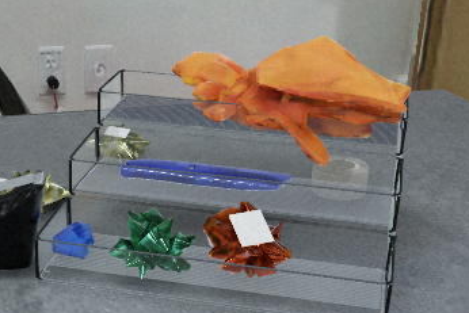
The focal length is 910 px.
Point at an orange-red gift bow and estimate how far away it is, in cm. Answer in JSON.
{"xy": [241, 245], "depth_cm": 64.7}
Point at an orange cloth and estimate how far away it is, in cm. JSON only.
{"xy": [298, 68], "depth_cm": 74.0}
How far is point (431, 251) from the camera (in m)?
0.734
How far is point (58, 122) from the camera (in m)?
1.000
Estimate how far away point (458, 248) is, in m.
0.739
